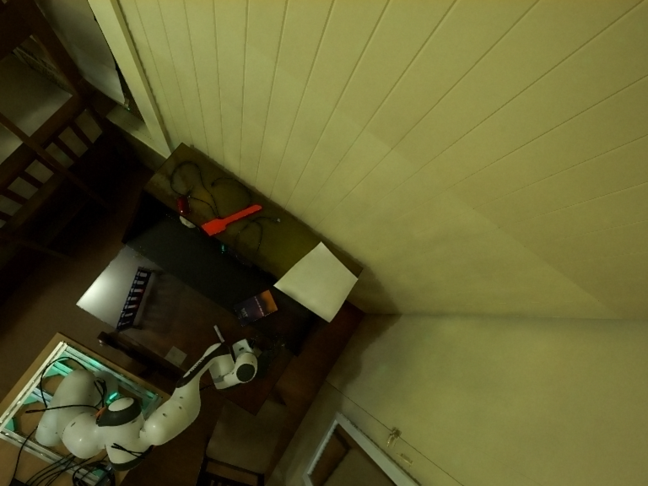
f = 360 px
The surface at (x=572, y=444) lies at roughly 0.8 metres from the camera.
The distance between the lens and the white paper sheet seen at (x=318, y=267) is 1.6 metres.
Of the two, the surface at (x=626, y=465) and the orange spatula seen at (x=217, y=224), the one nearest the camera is the surface at (x=626, y=465).
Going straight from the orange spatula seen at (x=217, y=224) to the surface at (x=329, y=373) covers 1.5 metres.
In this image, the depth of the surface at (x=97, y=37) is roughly 1.2 metres.
